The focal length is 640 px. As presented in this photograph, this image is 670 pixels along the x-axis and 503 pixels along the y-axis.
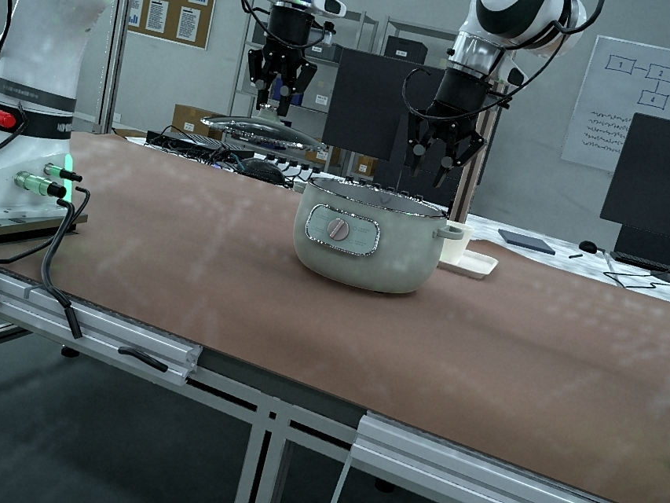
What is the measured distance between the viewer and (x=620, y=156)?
2.043 metres

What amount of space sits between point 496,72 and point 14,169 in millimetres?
708

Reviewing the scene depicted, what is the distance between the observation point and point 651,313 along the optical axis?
1.404 metres

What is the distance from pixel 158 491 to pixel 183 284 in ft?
3.240

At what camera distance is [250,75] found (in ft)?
3.812

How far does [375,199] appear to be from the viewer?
1197mm

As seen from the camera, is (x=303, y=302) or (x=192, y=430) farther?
(x=192, y=430)

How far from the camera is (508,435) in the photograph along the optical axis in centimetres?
63.6

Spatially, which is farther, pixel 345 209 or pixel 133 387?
pixel 133 387

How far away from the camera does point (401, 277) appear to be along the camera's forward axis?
1.001 metres

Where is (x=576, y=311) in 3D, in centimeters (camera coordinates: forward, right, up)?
(124.7, 47.1, -11.7)

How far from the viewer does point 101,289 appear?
753 millimetres

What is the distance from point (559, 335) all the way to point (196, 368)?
631 mm

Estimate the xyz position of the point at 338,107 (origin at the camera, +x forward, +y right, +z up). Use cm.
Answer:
(231.4, 1.1, 52.2)

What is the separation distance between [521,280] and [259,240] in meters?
0.606

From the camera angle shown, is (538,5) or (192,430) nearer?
(538,5)

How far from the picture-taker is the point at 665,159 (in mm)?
2002

